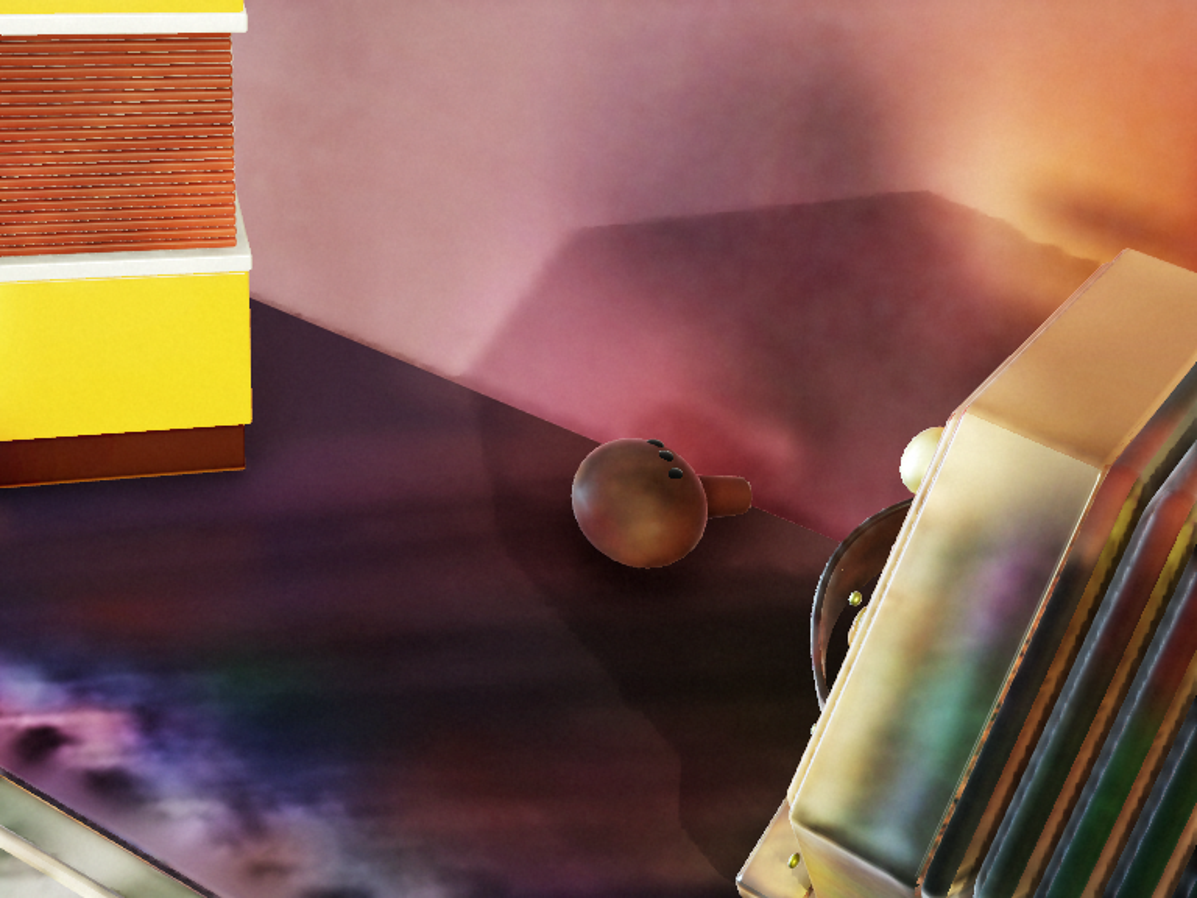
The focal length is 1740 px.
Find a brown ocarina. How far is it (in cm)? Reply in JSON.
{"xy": [636, 526], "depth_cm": 52.7}
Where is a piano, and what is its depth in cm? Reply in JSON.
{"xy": [117, 867], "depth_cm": 43.4}
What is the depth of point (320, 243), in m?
0.644
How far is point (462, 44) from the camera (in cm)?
56.7
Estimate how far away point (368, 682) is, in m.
0.498
